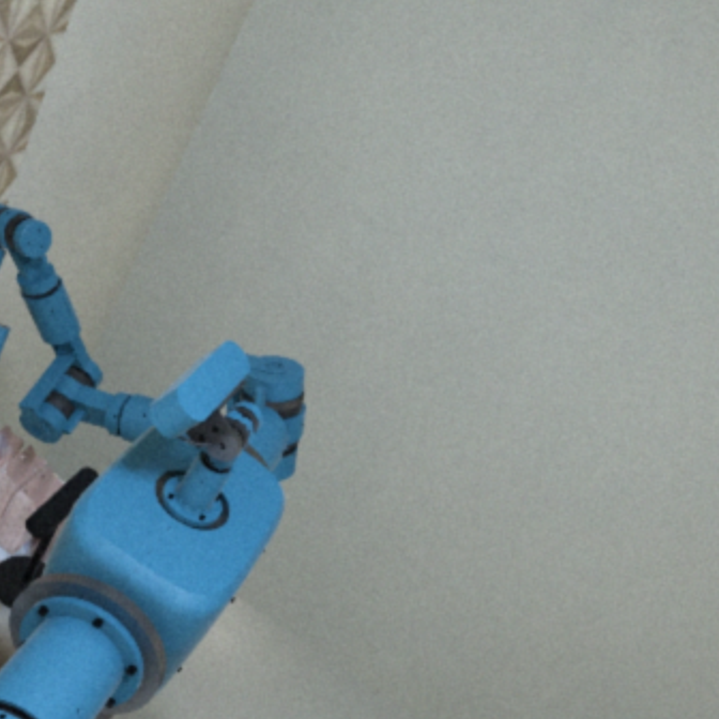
Measured point to point, the point at (459, 300) and the pink paper gift bag at (5, 441) are 115 centimetres apart.
Between the pink paper gift bag at (5, 441) and the point at (114, 583), the object deeper in the scene is the pink paper gift bag at (5, 441).
In camera coordinates, the point at (617, 527) has a depth of 243 centimetres.
The real-world distance between the point at (302, 182) and the point at (114, 583) is approximately 155 centimetres.
The distance between the lens and the point at (50, 717) is 79 centimetres.
From where the picture was taken, the point at (610, 381) is about 229 centimetres away.
The distance from the camera to the point at (20, 238) comes out to 133 centimetres.
The distance from the point at (617, 527) to the point at (610, 381) is 42 centimetres.
